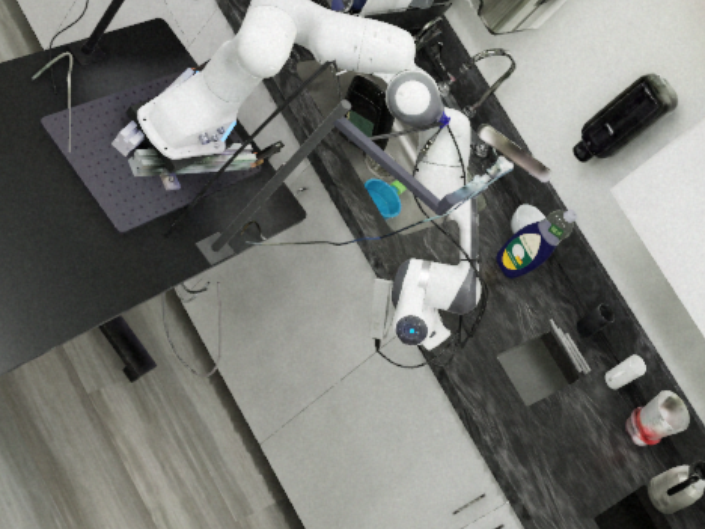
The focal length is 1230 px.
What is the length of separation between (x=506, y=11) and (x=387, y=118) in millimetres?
511

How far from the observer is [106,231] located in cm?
257.3

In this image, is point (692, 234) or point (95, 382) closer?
point (692, 234)

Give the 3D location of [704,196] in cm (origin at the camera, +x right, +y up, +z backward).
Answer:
(74.9, 14.4, -261.9)

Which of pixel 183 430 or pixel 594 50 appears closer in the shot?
pixel 594 50

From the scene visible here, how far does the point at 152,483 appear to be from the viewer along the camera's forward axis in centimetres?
330.0

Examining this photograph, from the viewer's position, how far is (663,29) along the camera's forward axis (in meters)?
2.965

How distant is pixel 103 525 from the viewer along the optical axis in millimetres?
3158

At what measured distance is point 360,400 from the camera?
309.9 cm

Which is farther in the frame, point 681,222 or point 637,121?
point 637,121

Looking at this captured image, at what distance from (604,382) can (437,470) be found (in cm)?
52.4

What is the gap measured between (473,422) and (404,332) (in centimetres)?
38.6

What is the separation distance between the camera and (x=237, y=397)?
3445 millimetres

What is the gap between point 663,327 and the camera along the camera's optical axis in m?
3.155

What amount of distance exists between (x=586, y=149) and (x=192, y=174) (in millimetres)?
996

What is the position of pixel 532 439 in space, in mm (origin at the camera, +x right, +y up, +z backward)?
(426, -414, -2910)

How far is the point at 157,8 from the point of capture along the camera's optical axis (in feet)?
10.833
